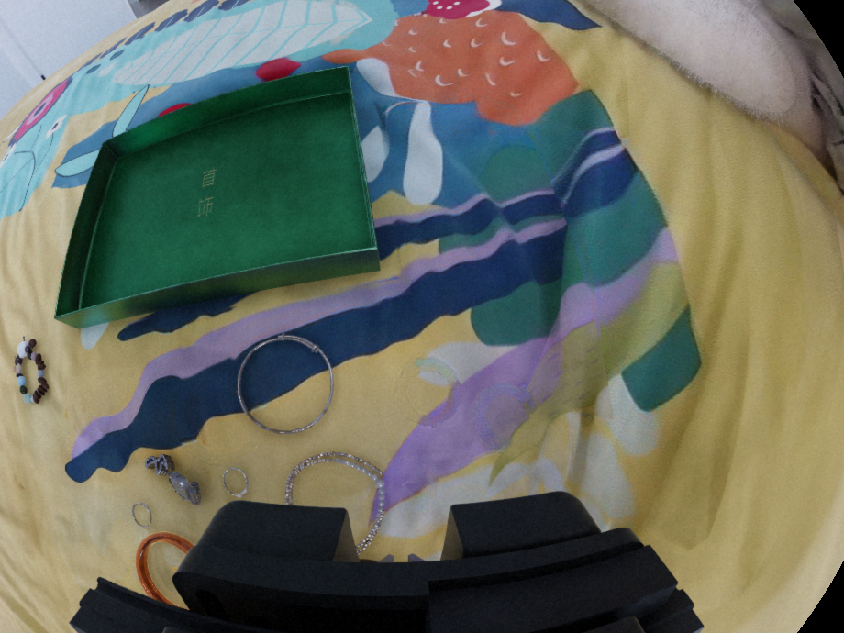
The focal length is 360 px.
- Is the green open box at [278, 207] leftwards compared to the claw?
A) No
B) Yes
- B
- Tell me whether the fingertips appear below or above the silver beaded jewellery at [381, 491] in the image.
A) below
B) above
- A
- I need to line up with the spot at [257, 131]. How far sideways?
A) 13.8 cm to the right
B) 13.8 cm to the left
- B
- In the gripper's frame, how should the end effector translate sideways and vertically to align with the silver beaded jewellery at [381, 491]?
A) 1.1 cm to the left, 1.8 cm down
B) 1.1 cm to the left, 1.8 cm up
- A
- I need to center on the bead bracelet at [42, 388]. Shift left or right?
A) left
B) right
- A
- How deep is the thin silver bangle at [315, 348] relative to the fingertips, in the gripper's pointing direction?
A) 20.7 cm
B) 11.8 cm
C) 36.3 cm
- B
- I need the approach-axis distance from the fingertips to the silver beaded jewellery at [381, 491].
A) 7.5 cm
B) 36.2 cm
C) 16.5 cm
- A
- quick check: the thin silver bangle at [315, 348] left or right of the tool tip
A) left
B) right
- A
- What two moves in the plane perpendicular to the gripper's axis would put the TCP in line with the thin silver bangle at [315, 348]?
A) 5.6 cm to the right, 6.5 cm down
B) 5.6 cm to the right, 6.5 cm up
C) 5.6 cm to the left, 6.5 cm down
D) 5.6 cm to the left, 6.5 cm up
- D
